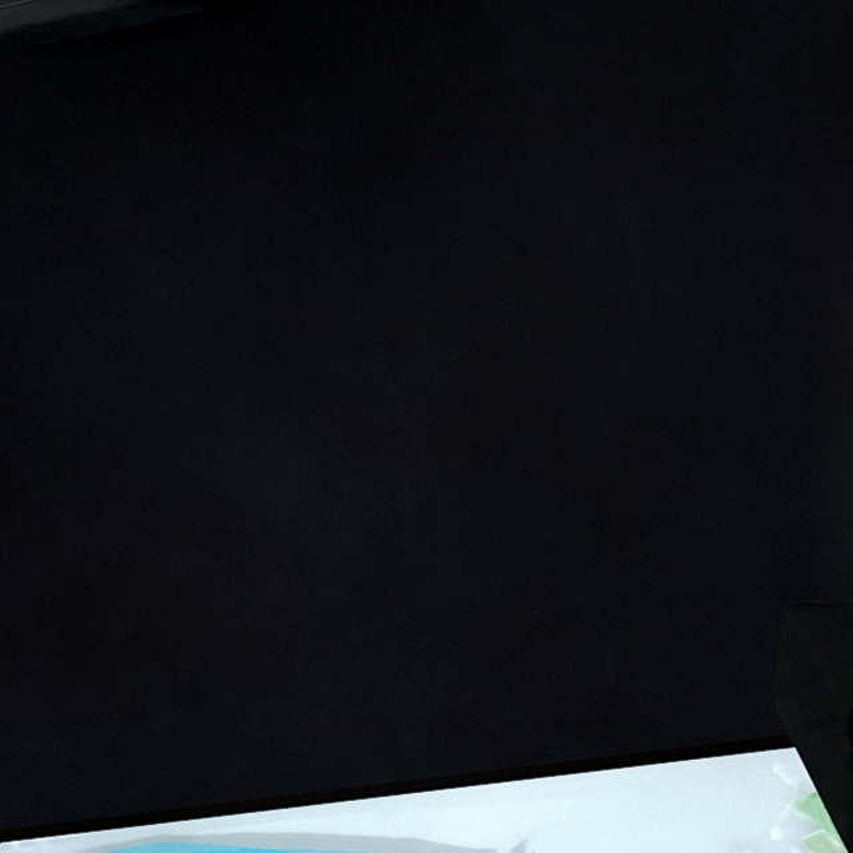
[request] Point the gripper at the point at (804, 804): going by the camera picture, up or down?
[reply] down
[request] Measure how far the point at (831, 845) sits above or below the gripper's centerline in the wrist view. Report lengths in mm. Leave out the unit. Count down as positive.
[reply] 164
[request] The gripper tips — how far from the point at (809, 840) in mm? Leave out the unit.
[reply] 278
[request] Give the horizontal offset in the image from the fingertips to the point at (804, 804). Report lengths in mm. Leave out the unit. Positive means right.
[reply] 149
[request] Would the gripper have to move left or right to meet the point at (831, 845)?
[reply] right
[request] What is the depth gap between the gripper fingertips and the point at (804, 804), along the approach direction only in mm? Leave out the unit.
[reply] 160
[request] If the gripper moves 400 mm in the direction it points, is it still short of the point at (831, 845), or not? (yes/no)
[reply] no
